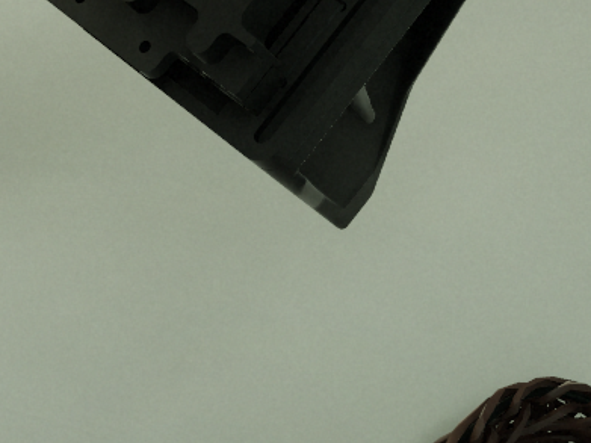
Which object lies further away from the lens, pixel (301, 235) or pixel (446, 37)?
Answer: pixel (446, 37)
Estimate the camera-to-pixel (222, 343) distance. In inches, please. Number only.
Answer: 22.2
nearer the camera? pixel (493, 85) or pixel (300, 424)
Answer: pixel (300, 424)
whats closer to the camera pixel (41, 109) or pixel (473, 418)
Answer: pixel (473, 418)
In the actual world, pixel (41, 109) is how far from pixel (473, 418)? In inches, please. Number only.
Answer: 10.1
